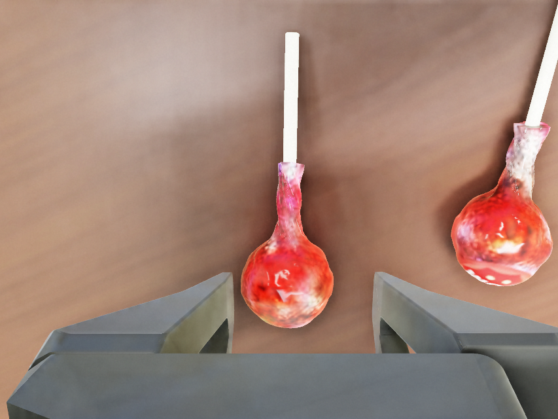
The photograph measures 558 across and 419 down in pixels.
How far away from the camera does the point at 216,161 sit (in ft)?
0.608

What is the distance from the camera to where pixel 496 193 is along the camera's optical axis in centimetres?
17.2

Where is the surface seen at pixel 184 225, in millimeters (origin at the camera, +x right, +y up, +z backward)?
(-28, -5, -193)

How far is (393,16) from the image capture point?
170 mm

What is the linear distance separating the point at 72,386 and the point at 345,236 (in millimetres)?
115

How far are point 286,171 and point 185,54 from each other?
0.042 metres

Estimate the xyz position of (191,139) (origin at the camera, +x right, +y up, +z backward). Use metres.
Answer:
(-0.025, 0.020, -0.183)

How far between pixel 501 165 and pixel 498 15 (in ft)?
0.138

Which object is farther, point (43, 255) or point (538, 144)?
point (43, 255)

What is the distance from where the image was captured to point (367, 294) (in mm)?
200

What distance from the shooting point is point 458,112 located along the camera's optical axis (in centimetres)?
17.8

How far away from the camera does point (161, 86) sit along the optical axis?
7.01 inches

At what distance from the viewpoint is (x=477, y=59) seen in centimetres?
17.3

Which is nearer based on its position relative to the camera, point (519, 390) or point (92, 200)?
point (519, 390)

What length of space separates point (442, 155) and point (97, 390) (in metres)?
0.124

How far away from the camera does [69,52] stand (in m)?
0.175

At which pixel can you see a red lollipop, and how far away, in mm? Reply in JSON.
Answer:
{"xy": [301, 272], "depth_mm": 172}

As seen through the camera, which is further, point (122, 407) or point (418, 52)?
point (418, 52)
